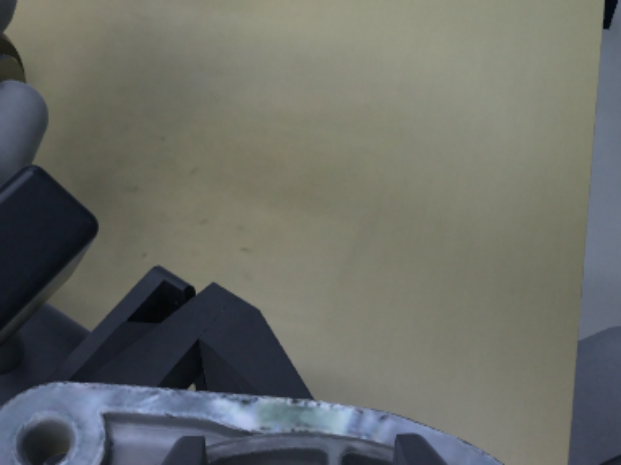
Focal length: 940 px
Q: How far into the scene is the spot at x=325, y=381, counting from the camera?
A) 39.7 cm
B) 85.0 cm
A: A
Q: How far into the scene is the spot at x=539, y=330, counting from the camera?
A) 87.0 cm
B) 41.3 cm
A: B
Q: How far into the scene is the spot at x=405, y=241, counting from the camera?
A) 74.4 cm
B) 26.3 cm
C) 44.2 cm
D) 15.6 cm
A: C
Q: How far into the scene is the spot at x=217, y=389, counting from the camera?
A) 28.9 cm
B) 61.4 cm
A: A
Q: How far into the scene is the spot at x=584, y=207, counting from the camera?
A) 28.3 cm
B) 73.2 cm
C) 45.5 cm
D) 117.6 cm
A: C
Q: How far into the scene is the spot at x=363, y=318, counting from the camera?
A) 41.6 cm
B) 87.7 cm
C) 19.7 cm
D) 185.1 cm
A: A
